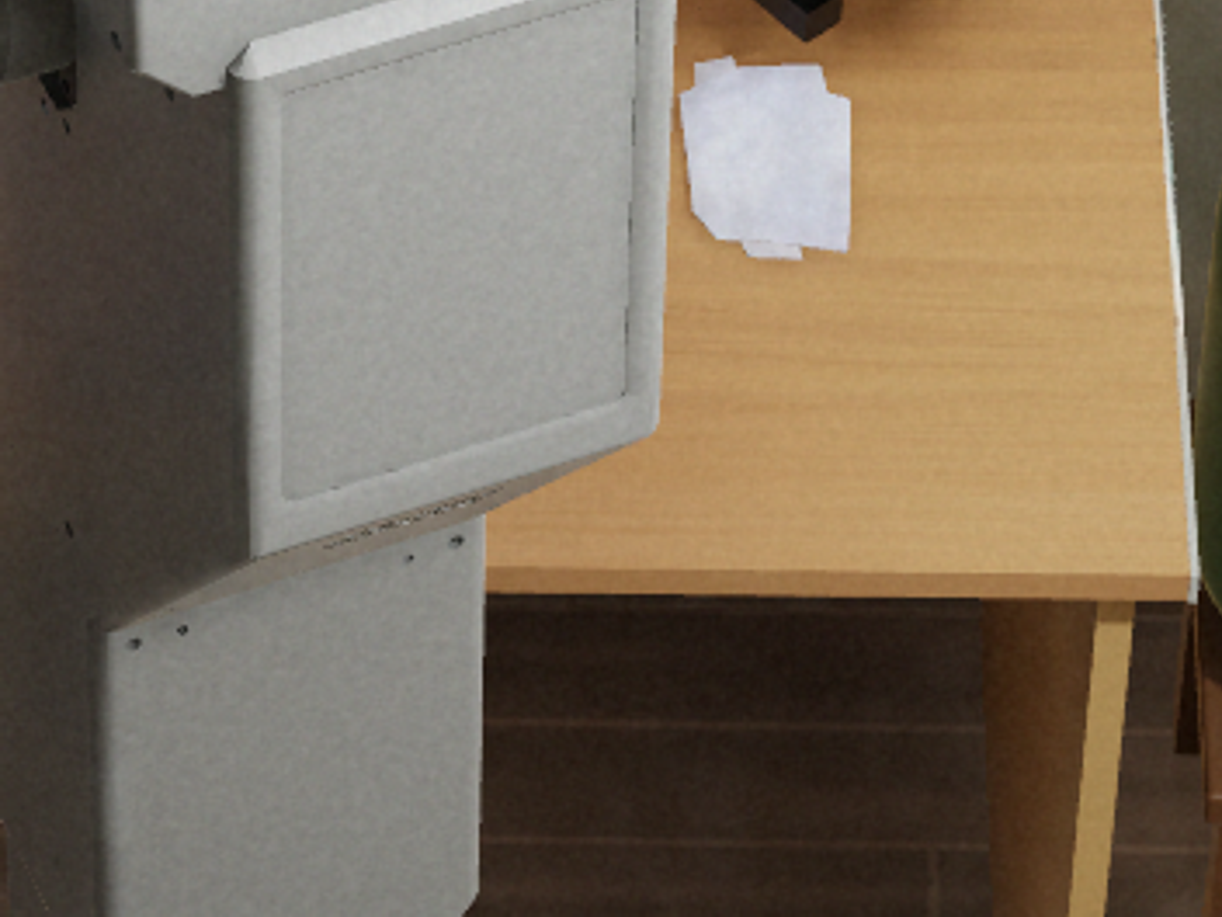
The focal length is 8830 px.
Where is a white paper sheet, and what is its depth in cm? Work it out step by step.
Location: (737, 147)
Edges: (687, 159), (850, 159)
Size in the image = 850 − 687 = 163 px
Actual size ≈ 8.2 cm
Distance from the camera = focal length × actual size / size in the image = 8830 × 8.2 / 163 = 444.2 cm
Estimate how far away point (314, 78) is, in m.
3.326
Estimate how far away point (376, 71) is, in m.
3.344
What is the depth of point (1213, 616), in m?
4.901
